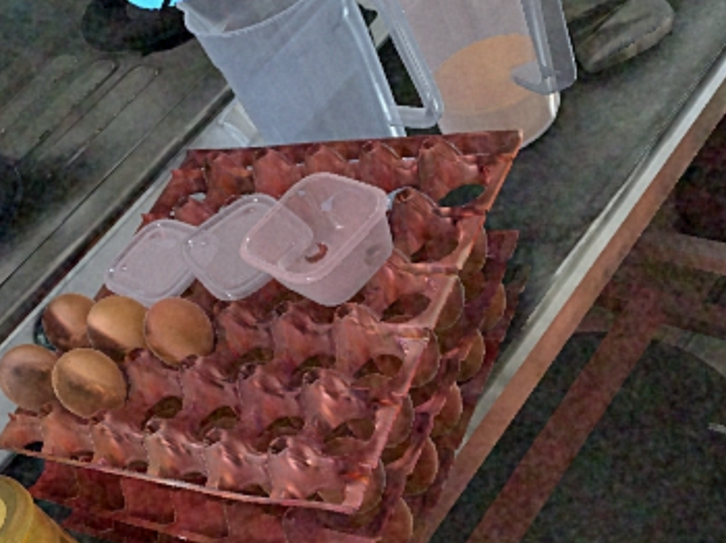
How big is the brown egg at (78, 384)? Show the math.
Physical size ≈ 4.1 cm
Edges: (56, 392), (120, 371)
Apparent size = √((120 − 56)² + (392 − 371)²) = 67 px
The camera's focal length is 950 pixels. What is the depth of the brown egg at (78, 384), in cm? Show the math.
Distance = focal length × physical size / apparent size = 950 × 4.1 / 67 = 58.1 cm
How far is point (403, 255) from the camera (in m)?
0.59
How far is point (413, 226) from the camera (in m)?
0.60
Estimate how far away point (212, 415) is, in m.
0.65
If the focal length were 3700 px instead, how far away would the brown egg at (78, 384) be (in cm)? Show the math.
Distance = focal length × physical size / apparent size = 3700 × 4.1 / 67 = 226.4 cm
